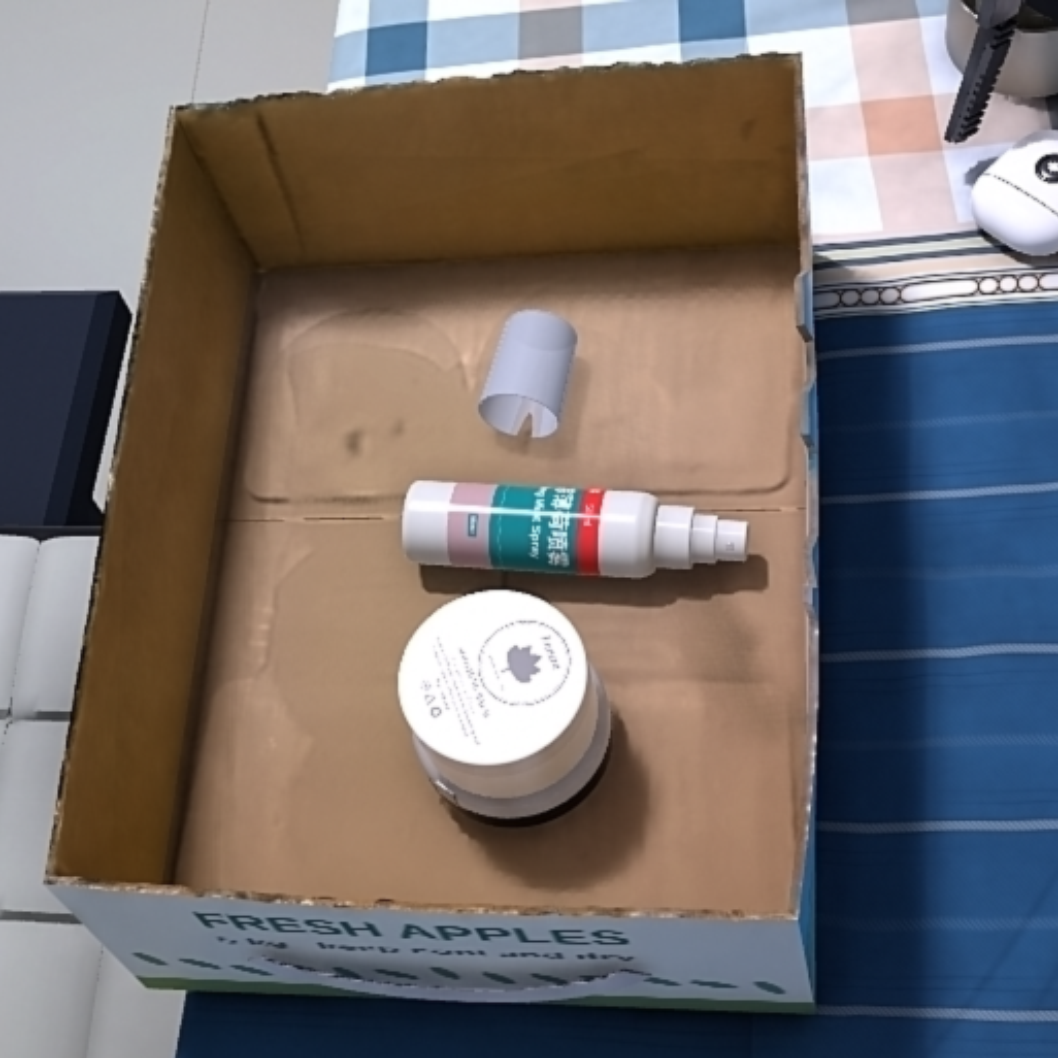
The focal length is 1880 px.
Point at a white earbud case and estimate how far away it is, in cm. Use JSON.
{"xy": [1038, 186], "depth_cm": 77.0}
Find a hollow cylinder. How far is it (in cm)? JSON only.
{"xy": [529, 378], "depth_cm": 76.8}
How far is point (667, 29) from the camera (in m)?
0.882
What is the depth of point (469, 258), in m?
0.841
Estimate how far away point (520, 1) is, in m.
0.913
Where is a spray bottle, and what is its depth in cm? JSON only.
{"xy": [625, 516], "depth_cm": 72.7}
